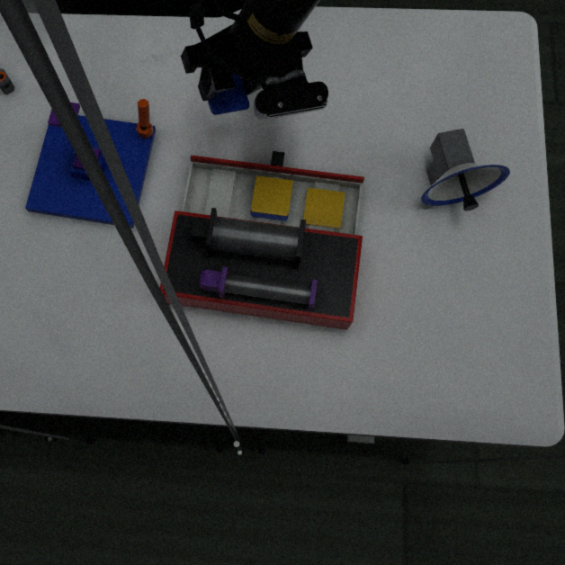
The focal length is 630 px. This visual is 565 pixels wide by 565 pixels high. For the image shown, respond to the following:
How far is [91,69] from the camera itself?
2.890ft

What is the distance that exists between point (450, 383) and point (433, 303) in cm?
10.1

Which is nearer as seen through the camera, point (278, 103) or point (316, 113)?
point (278, 103)

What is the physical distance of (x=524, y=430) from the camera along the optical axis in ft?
2.520

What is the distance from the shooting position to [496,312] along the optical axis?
80.8 centimetres

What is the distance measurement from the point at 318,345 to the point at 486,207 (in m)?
0.287

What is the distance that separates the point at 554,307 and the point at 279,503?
2.800 ft

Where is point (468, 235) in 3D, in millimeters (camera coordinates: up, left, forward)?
(59, -235, 837)

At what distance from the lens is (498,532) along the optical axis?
56.97 inches

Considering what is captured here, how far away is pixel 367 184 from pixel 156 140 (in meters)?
0.291

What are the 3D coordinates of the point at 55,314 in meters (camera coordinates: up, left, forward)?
(-0.041, 0.290, 0.776)

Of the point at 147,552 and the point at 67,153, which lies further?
the point at 147,552

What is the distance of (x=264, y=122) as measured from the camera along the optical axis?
869 mm

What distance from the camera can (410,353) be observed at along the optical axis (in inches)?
31.00

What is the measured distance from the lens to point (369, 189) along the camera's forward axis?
84.8 centimetres

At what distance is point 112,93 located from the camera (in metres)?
0.872

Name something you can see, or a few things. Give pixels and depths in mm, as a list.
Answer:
- dark grey column (251,238): 730 mm
- grey purple-ended rod (296,295): 731 mm
- satellite dish (465,179): 795 mm
- yellow square tile (330,213): 819 mm

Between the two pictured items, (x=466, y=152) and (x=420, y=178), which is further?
(x=420, y=178)
